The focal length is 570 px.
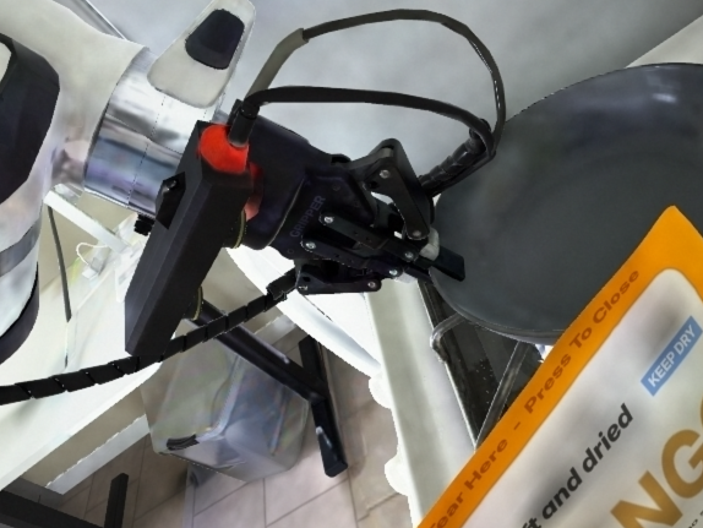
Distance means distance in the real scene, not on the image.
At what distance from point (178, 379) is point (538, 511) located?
5.802 ft

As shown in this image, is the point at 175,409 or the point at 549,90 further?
the point at 175,409

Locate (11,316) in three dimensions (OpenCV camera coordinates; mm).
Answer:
(-175, 27, 298)

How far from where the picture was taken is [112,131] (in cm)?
28.1

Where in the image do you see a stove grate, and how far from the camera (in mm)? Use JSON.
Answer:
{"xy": [494, 413], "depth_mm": 336}

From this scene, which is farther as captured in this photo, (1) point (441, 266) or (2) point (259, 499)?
(2) point (259, 499)

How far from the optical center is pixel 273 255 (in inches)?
23.87

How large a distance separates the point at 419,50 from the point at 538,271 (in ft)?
0.79

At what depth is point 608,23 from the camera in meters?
0.50

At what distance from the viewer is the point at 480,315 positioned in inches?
13.14

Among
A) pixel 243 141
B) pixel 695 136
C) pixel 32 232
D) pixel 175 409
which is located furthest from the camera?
pixel 175 409

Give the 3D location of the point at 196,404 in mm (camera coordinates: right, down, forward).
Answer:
(-444, 404, 1647)

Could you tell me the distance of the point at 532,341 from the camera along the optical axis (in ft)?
0.97

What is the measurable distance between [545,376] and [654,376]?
4.0 cm

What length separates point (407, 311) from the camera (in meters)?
0.49

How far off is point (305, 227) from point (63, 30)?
6.35 inches

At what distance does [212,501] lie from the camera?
1.88 m

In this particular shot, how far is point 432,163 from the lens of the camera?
565mm
